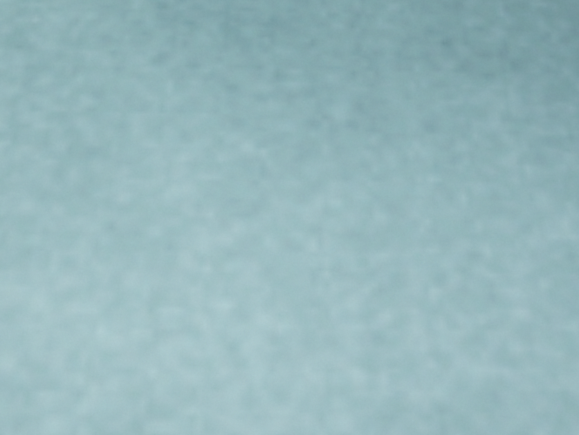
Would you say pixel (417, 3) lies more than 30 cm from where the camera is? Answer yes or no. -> Yes.
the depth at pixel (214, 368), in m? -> I'd estimate 0.428 m.
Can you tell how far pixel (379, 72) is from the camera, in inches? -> 20.1 in or so.
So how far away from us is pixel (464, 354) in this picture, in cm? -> Estimated at 43.1 cm.
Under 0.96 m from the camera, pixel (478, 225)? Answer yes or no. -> Yes.
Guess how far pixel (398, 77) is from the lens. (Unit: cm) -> About 51.0 cm.
